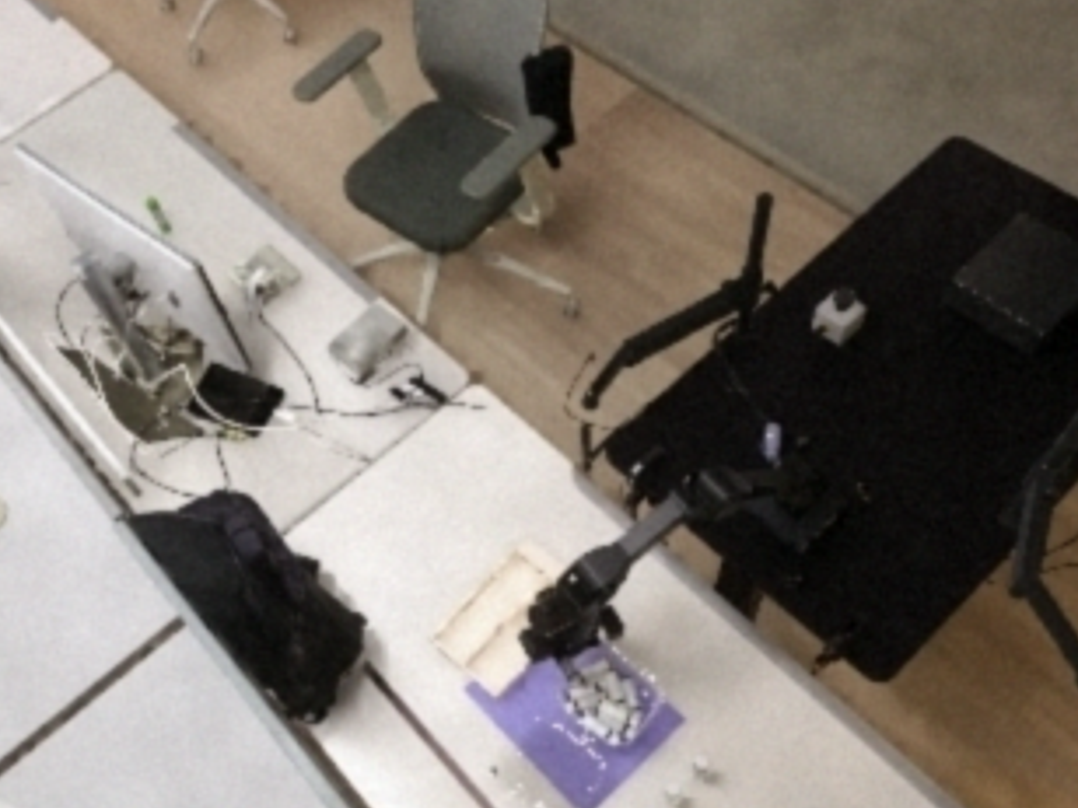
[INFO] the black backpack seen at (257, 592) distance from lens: 6 ft
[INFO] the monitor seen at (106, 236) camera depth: 8 ft
